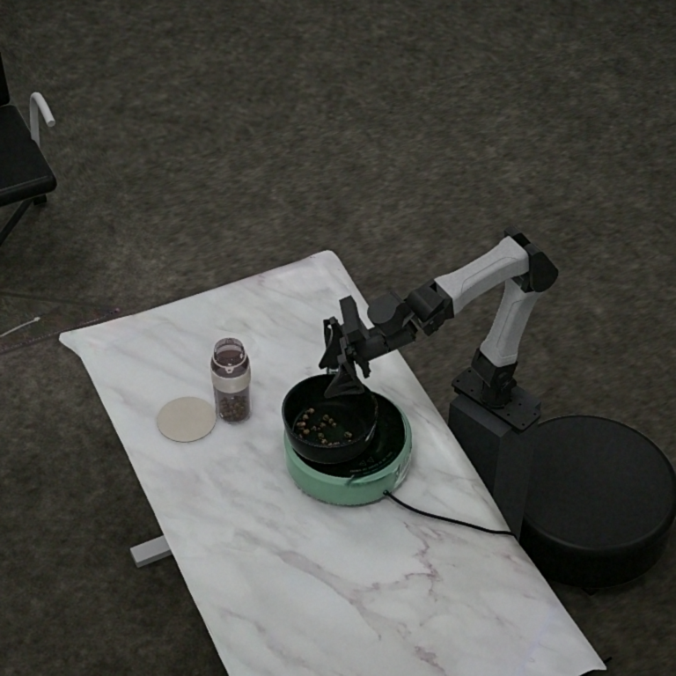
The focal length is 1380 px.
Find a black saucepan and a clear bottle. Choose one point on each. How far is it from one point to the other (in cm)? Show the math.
Black saucepan: pixel (345, 413), depth: about 284.0 cm
Clear bottle: pixel (234, 407), depth: about 289.4 cm
Difference in the image plane: about 23.2 cm
Depth difference = 289.4 - 284.0 = 5.4 cm
Distance = sqrt(difference in the image plane^2 + depth difference^2) = sqrt(23.2^2 + 5.4^2) = 23.8 cm
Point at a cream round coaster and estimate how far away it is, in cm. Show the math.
Location: (182, 423)
Edge pixels: (156, 419), (216, 419)
Size in the image = 216 - 156 = 60 px
Physical size: about 12.7 cm
Depth = focal length * physical size / size in the image = 1380 * 12.7 / 60 = 292.1 cm
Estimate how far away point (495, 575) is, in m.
2.671
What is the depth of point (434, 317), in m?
2.589
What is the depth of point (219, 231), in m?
4.441
